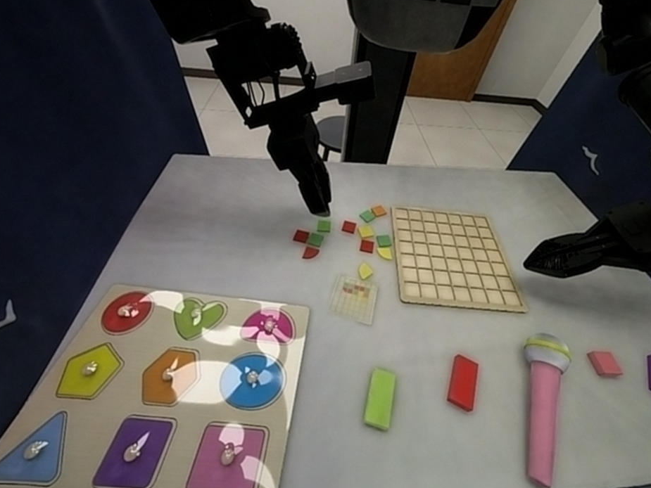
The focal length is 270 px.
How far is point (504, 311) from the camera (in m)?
0.445
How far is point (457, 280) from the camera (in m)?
0.473
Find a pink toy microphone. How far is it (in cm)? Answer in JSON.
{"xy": [544, 428], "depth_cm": 31.9}
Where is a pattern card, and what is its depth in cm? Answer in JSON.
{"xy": [350, 296], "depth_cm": 43.3}
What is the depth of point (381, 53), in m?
0.636
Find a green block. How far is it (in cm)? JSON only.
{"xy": [385, 385], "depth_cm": 34.2}
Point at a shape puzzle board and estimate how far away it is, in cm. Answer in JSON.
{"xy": [172, 378], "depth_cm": 32.1}
